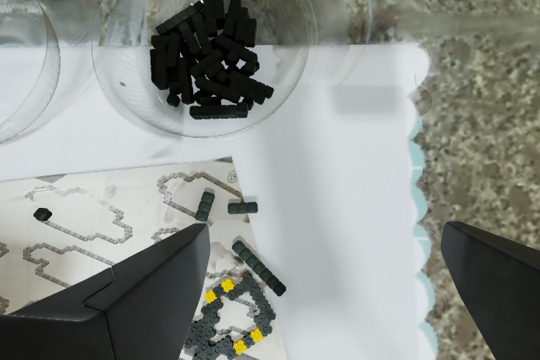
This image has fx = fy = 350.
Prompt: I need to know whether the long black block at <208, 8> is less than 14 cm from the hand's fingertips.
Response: No

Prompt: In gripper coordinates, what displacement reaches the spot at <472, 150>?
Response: Right 14.2 cm, down 2.3 cm, forward 18.9 cm

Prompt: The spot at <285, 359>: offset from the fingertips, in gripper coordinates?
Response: Left 1.4 cm, down 16.0 cm, forward 10.4 cm

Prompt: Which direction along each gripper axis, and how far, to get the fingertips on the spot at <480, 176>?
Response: Right 14.7 cm, down 4.2 cm, forward 17.8 cm

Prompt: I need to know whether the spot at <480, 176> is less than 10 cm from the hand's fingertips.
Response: No

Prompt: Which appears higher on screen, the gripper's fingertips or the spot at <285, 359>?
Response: The gripper's fingertips

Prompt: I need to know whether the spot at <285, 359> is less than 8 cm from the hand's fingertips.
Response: No

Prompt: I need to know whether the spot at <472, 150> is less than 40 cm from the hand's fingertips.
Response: Yes

